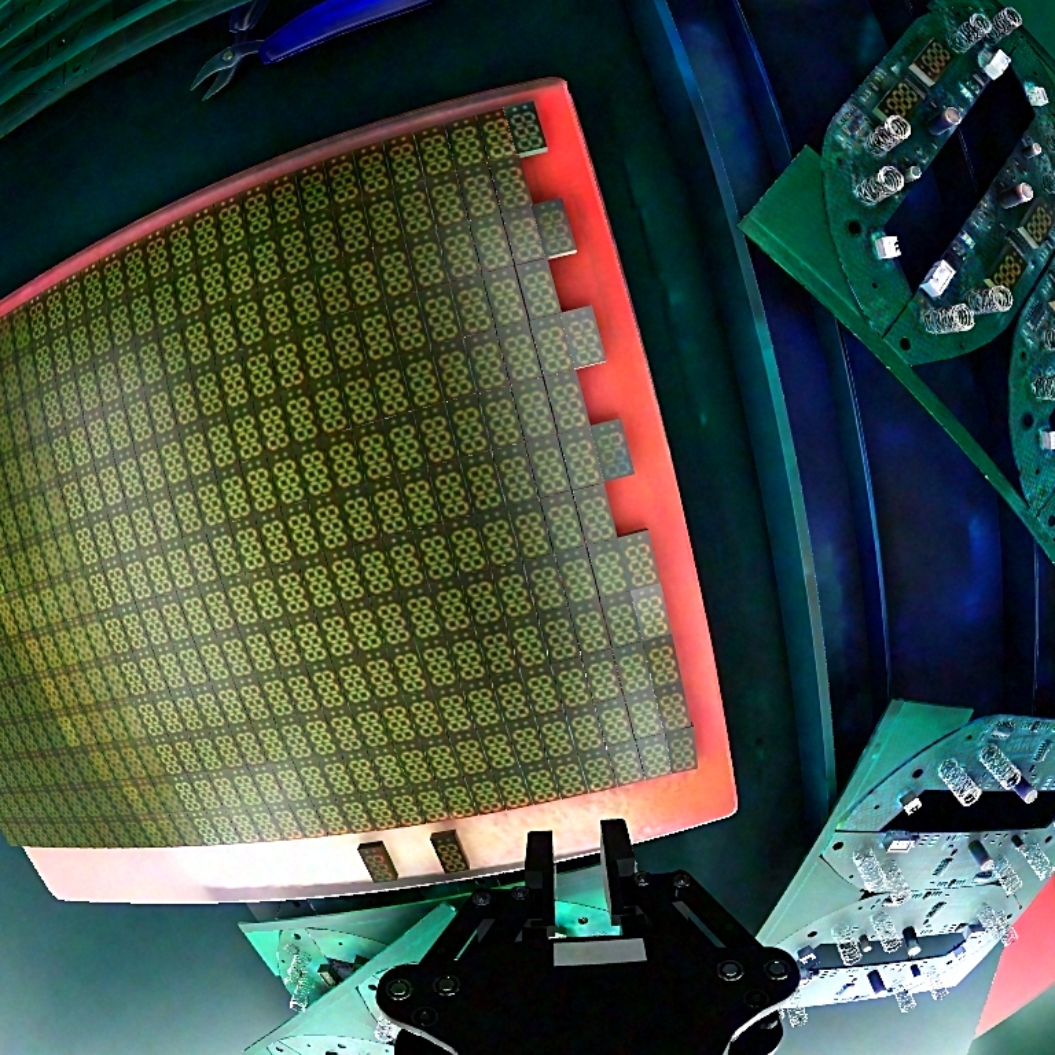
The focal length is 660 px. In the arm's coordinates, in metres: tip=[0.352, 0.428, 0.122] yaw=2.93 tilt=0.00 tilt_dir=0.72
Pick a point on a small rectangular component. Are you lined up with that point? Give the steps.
Small rectangular component: at (644, 596)
Going straight down, the gripper lands at: (570, 761)
Offset right in the image ~ 0.028 m
Offset up in the image ~ 0.062 m
Image right, in the arm's axes = (cos(yaw), sin(yaw)) = (cos(2.93), sin(2.93)) = (-0.978, 0.210)
Image up, in the arm's axes = (-sin(yaw), cos(yaw)) = (-0.210, -0.978)
Move = offset right * image right + offset up * image up = 0.028 * (-0.978, 0.210) + 0.062 * (-0.210, -0.978) = (-0.040, -0.055) m
Target = tip + move = (0.352, 0.428) + (-0.040, -0.055) = (0.312, 0.373) m
Distance to move = sqrt((-0.040)**2 + (-0.055)**2) = 0.068 m
Lined up (within 0.02 m)? 0.068 >= 0.02, so no
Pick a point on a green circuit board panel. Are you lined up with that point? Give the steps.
Green circuit board panel: at (965, 868)
Going straight down, the gripper lands at: (570, 761)
Offset right in the image ~ 0.178 m
Offset up in the image ~ -0.077 m
Image right, in the arm's axes = (cos(yaw), sin(yaw)) = (cos(2.93), sin(2.93)) = (-0.978, 0.210)
Image up, in the arm's axes = (-sin(yaw), cos(yaw)) = (-0.210, -0.978)
Move = offset right * image right + offset up * image up = 0.178 * (-0.978, 0.210) + (-0.077) * (-0.210, -0.978) = (-0.158, 0.113) m
Target = tip + move = (0.352, 0.428) + (-0.158, 0.113) = (0.194, 0.541) m
Distance to move = sqrt((-0.158)**2 + 0.113**2) = 0.194 m
Lined up (within 0.02 m)? 0.194 >= 0.02, so no
